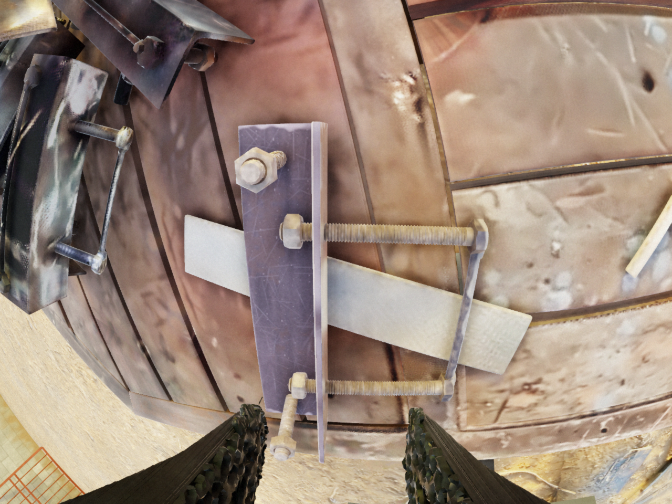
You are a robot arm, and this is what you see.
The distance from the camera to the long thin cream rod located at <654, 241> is 11 centimetres.
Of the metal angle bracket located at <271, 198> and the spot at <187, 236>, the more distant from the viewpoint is the spot at <187, 236>.
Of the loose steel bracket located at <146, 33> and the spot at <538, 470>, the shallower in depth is the loose steel bracket located at <146, 33>.
